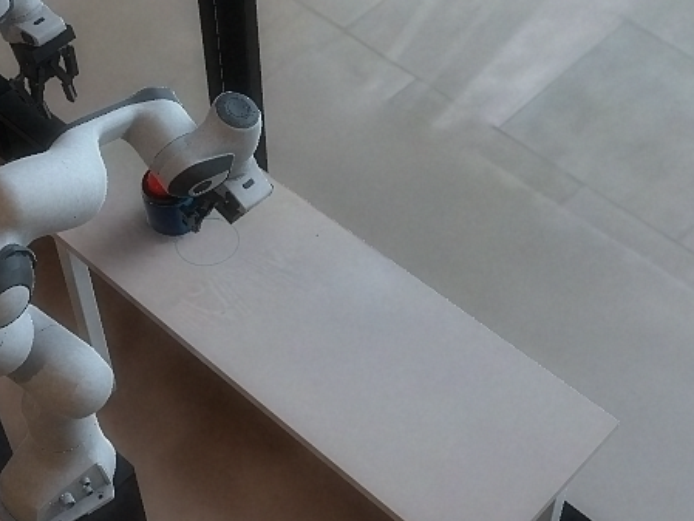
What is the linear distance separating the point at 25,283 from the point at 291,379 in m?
0.715

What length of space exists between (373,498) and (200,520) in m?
0.886

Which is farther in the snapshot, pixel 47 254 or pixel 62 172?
pixel 47 254

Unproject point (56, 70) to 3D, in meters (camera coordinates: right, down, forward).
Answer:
(-0.524, -0.343, 2.374)

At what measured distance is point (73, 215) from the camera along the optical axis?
1.770 m

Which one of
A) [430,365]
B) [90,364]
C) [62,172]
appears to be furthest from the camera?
[430,365]

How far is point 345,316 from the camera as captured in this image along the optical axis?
2.402 metres

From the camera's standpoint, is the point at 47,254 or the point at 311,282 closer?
the point at 311,282

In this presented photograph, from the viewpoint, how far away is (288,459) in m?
3.064

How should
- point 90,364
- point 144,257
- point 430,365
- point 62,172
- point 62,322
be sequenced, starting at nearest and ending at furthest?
point 62,172 → point 90,364 → point 430,365 → point 144,257 → point 62,322

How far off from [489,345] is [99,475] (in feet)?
2.325

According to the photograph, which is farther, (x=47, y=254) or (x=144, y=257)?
(x=47, y=254)

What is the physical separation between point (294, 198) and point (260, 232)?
0.347ft

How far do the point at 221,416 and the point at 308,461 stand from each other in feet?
0.778

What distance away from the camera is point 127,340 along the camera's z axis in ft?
10.728

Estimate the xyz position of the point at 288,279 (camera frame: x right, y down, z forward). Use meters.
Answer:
(-0.108, 0.034, 2.454)

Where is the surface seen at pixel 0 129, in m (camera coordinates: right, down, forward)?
(-0.934, -0.354, 3.552)

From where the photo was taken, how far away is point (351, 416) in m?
2.272

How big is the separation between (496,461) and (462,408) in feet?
0.370

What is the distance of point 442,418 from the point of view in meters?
2.270

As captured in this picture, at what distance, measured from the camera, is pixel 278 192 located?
8.486 ft

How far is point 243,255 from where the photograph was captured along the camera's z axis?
8.165 feet

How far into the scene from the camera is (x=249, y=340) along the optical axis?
2369 millimetres
